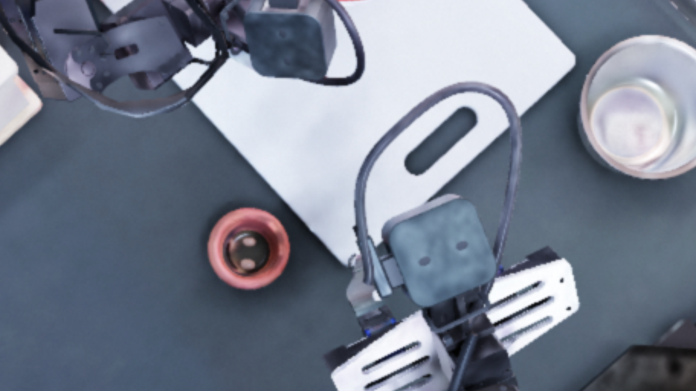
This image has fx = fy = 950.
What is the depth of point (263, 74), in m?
0.57
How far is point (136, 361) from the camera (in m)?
0.83
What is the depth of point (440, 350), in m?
0.54
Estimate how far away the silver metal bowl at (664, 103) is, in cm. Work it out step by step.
Physical span ≈ 12.2 cm
Edges: (638, 178), (666, 36)
Span in the image = √((666 − 638)² + (178 − 36)²) = 145 px
Distance from the camera = focal length × physical span ÷ span in the image = 950 × 12.2 ÷ 145 = 79.9 cm
